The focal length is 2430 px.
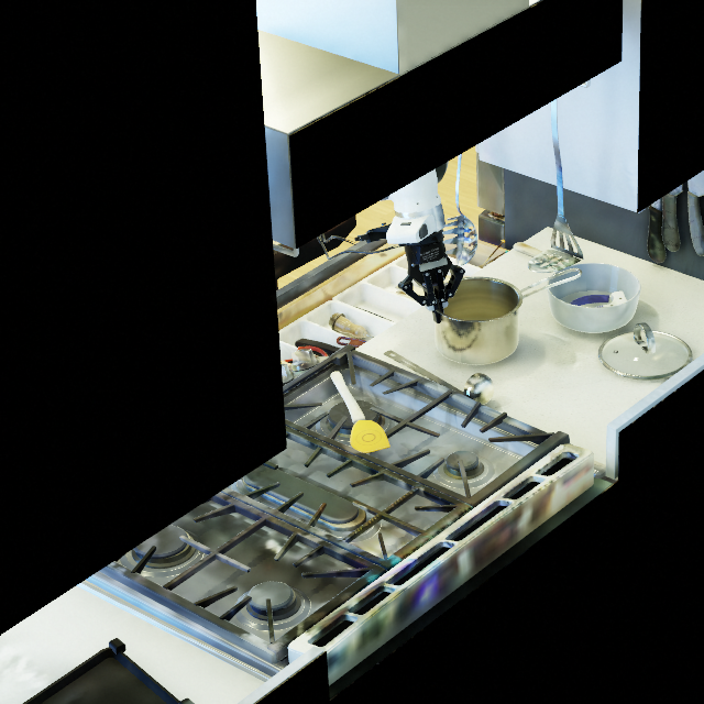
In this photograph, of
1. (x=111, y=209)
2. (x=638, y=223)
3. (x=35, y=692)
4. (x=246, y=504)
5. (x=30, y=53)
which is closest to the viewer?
(x=30, y=53)

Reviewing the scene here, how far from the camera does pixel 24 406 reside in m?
2.99

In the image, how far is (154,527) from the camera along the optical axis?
10.686 ft

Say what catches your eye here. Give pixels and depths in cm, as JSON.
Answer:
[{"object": "pot lid", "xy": [649, 359], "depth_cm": 449.2}, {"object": "spatula", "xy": [370, 441], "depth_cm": 423.0}, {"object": "black stove grate", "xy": [462, 404], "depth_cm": 434.2}, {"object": "hanging turner", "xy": [563, 252], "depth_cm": 406.5}, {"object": "gas cooktop", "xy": [204, 618], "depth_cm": 383.5}, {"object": "steel saucepan", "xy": [491, 308], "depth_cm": 463.5}]

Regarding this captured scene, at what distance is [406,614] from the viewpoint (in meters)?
3.85

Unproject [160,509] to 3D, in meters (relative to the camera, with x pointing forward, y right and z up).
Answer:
(3.254, -0.257, -0.211)

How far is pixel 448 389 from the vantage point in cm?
437.7

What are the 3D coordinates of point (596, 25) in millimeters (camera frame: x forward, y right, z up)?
(3697, 372, 495)

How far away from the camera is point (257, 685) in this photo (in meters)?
3.75

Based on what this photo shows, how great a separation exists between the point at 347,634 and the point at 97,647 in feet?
1.35

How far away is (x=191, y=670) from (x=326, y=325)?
1.34m

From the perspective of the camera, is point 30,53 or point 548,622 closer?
point 30,53

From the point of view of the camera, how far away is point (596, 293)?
4.73 meters

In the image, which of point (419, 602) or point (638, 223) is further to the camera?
point (638, 223)

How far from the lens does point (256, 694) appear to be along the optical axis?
11.759ft

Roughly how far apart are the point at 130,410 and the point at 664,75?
1203 mm

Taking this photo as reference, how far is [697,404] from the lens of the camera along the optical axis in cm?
432.8

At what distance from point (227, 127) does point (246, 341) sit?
32.2 centimetres
